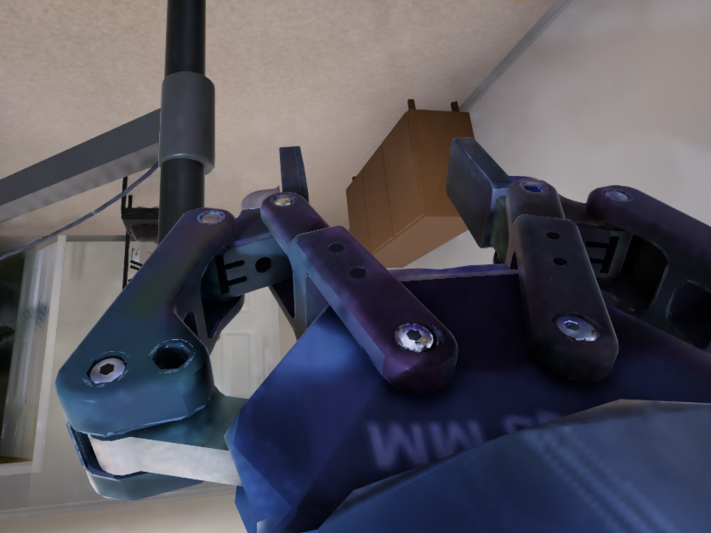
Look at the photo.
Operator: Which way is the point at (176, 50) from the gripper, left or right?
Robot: For alignment with the point at (176, 50), the direction of travel is left.
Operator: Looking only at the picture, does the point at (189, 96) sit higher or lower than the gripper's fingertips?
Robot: The point at (189, 96) is higher in the picture.
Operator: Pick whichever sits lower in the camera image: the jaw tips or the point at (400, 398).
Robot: The point at (400, 398) is lower in the camera image.
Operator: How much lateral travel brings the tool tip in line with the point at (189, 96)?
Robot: Seen from the wrist camera, the point at (189, 96) is offset from the fingertips by 3.4 inches left.
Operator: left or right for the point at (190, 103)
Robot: In the photo, the point at (190, 103) is found to the left of the gripper.
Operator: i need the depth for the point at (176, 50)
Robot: The distance between the lens and the point at (176, 50) is 12.5 inches.
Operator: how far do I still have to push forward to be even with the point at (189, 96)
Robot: Looking down the gripper's axis, the fingertips are behind the point at (189, 96) by 5.7 inches.
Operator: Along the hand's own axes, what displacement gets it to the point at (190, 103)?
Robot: The hand-frame displacement from the fingertips to the point at (190, 103) is 3.4 inches left, 0.8 inches down and 5.6 inches forward.
